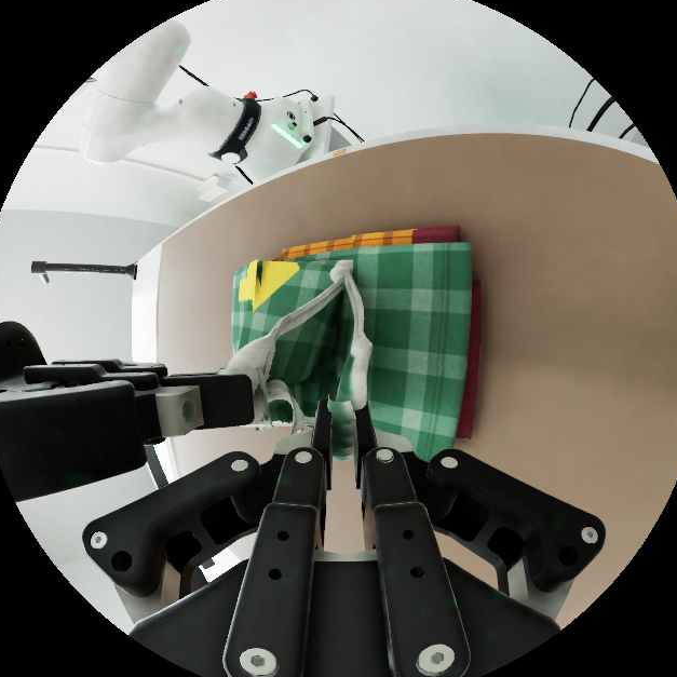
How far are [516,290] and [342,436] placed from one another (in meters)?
0.15

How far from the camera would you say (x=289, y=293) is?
0.632 feet

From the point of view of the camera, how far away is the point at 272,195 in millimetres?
269

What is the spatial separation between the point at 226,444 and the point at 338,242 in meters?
0.35

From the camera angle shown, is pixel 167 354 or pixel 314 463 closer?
pixel 314 463

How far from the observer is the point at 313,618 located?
0.078 feet

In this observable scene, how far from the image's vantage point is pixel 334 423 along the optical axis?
0.309ft

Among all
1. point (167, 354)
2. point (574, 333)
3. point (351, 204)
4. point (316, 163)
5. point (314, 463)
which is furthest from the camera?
point (167, 354)

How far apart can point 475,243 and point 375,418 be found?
0.15 m

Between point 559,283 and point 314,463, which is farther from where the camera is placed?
point 559,283

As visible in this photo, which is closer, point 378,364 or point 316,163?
point 378,364

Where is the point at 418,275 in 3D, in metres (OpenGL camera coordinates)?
(0.052, 0.041, -0.154)

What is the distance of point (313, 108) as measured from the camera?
385 mm

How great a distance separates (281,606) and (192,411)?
0.252ft

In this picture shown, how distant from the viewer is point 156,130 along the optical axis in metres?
0.20

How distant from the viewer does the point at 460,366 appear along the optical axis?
0.14 metres

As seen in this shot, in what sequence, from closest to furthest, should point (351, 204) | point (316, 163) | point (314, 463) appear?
point (314, 463), point (351, 204), point (316, 163)

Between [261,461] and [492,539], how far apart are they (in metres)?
0.32

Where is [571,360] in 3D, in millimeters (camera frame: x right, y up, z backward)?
(158, -14, -118)

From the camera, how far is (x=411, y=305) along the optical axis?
158 millimetres

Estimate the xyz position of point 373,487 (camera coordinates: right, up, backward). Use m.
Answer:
(0.009, -0.038, -0.056)

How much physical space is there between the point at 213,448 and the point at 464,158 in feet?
1.76

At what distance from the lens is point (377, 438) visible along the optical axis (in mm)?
83
